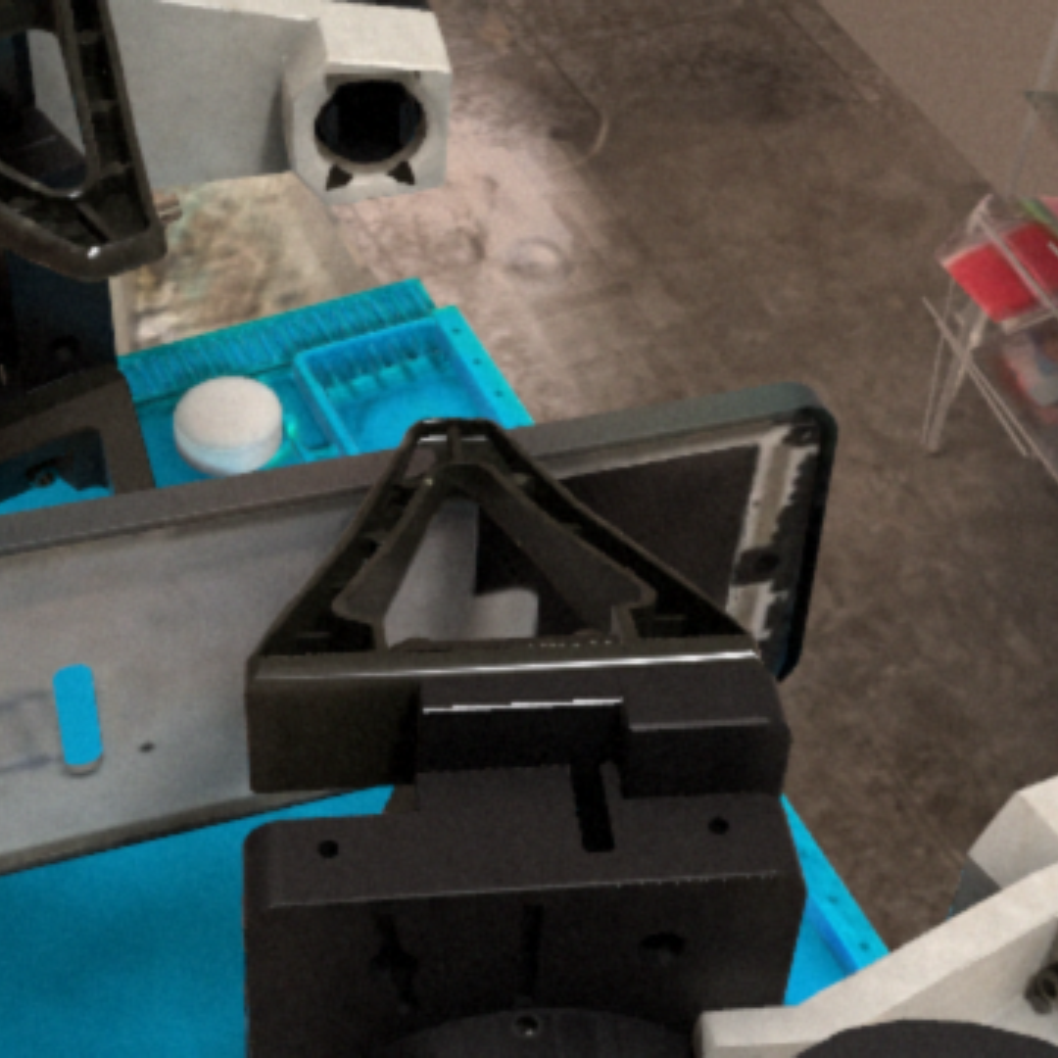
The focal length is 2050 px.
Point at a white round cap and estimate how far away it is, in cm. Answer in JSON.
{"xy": [224, 424], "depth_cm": 61.1}
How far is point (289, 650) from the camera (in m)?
0.256
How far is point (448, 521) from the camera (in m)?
0.312
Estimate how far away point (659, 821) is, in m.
0.236
